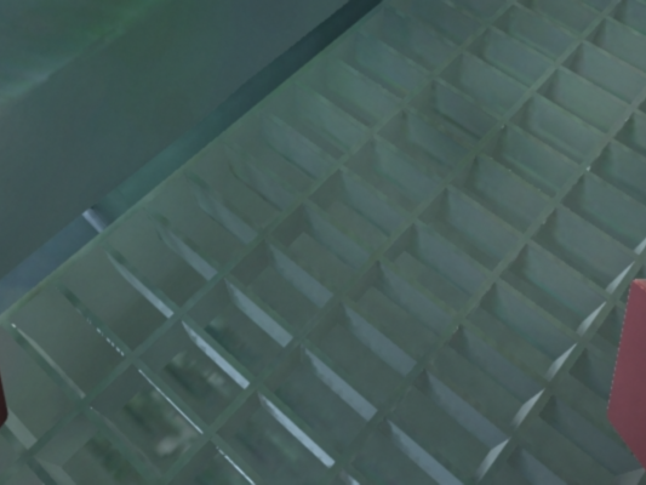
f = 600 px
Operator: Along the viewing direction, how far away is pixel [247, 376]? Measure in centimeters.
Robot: 30.0 cm
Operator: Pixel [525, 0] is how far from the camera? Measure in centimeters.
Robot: 44.9 cm
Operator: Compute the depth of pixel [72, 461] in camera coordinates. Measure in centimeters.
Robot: 40.0 cm
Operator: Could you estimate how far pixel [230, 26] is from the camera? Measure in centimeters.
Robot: 33.5 cm
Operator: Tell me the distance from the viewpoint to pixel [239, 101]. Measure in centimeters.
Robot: 37.6 cm
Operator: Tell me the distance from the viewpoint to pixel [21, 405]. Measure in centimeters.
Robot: 37.3 cm
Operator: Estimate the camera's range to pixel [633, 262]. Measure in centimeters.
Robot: 33.6 cm
